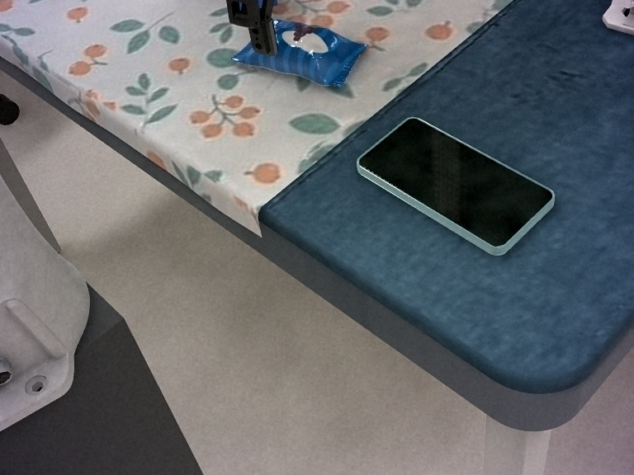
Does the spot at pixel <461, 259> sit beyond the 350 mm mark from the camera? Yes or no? Yes.
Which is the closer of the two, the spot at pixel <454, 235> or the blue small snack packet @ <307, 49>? spot at pixel <454, 235>
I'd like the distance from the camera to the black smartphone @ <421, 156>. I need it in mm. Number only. 722
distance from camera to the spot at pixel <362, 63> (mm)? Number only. 825
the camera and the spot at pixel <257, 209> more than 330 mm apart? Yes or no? Yes.
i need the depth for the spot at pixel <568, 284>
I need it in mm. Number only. 634
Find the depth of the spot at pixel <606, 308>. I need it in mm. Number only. 617
